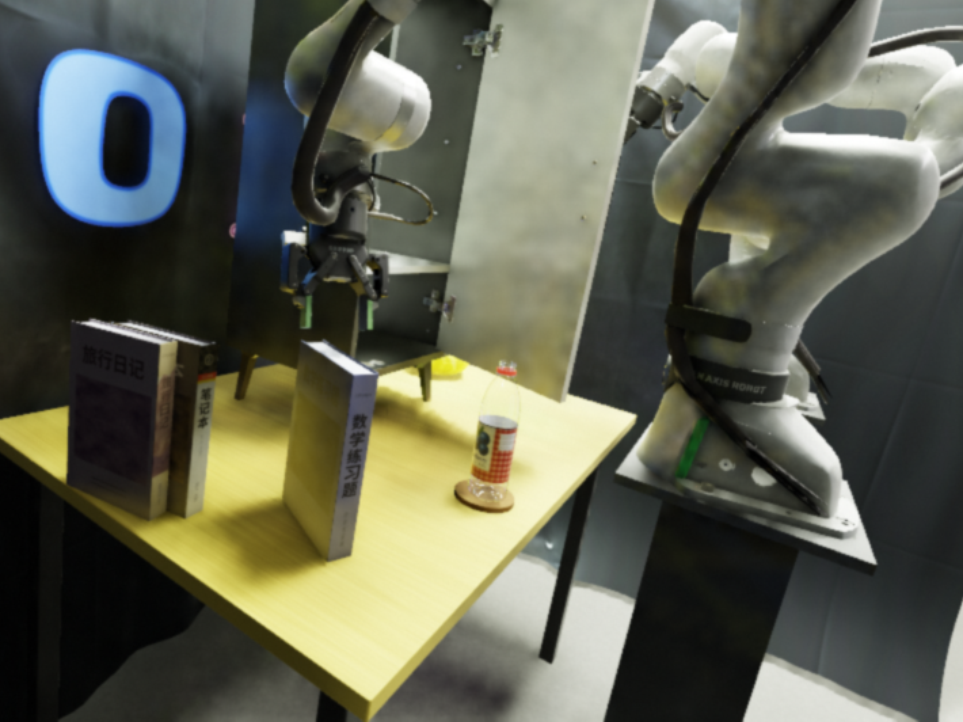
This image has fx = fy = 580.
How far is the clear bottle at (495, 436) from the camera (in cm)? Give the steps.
Actual size ~ 22.4 cm
Endpoints: (485, 500), (508, 361)
Apparent size = sqrt((508 - 485)**2 + (500 - 361)**2) = 141 px
Depth = focal length * actual size / apparent size = 580 * 22.4 / 141 = 92.1 cm
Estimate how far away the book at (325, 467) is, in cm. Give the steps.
Actual size ~ 25.7 cm
Endpoints: (316, 548), (340, 350)
Apparent size = sqrt((340 - 316)**2 + (548 - 350)**2) = 199 px
Depth = focal length * actual size / apparent size = 580 * 25.7 / 199 = 74.9 cm
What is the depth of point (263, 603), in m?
0.633
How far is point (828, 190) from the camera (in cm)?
54.6
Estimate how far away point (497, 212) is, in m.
1.185
